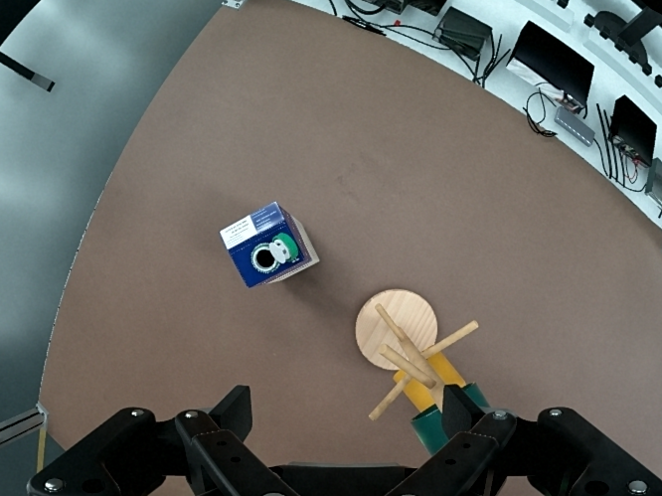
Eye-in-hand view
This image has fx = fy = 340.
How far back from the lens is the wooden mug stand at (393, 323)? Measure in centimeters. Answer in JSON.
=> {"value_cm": 41.9}
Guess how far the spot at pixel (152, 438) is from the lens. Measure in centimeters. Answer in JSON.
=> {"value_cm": 8.7}
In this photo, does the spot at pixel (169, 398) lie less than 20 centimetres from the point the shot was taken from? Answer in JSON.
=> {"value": false}
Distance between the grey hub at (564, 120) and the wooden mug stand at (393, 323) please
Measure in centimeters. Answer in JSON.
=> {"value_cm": 54.0}
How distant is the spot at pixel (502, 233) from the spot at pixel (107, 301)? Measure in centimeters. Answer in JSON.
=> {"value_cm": 77.0}
